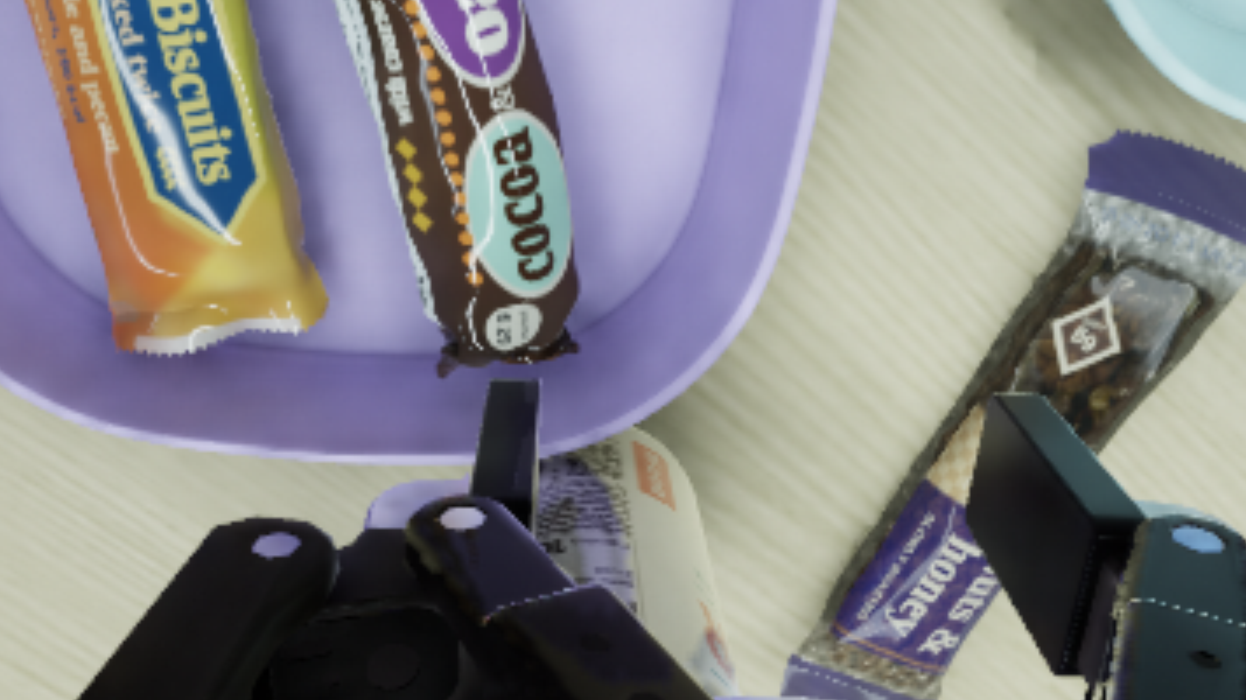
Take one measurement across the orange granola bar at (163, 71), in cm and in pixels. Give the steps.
Real span ≈ 3.9 cm
Endpoints: (56, 99), (258, 48)
Apparent span = √((258 - 56)² + (99 - 48)²) = 208 px
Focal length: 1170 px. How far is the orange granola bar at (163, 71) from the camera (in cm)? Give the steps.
Depth = focal length · real span / apparent span = 1170 · 3.9 / 208 = 21.9 cm
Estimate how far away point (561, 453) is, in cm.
25.4
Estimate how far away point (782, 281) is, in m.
0.26
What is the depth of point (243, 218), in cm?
22.8
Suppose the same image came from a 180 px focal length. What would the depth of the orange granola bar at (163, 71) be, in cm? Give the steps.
Depth = focal length · real span / apparent span = 180 · 3.9 / 208 = 3.4 cm
